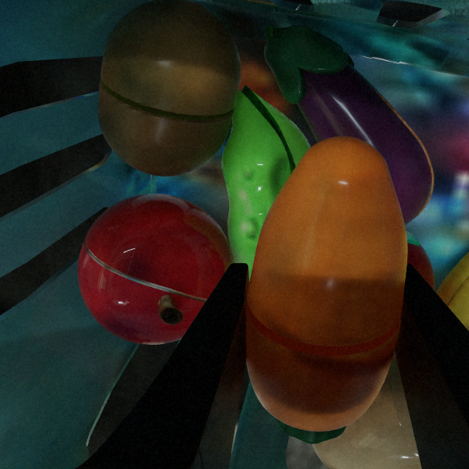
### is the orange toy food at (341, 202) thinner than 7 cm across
yes

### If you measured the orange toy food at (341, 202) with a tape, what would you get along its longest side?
4.0 cm

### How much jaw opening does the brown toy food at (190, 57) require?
4.1 cm

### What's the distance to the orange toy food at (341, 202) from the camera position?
9.8 cm

